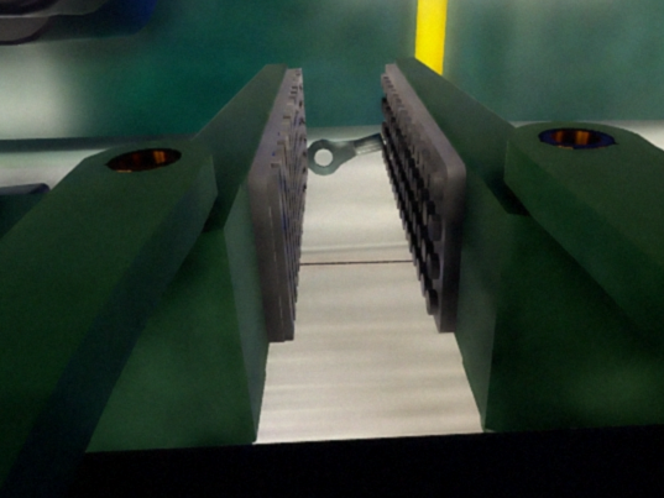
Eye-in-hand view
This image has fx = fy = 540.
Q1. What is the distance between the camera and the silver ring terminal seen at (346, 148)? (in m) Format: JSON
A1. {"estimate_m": 0.124}

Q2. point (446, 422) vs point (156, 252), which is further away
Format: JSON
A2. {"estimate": "point (446, 422)"}

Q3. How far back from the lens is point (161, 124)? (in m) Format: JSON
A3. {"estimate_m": 0.193}

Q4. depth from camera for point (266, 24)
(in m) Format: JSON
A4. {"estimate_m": 0.181}

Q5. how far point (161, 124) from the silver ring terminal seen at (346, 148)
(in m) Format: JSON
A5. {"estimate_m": 0.097}

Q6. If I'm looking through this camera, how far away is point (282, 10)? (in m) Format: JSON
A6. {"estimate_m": 0.179}

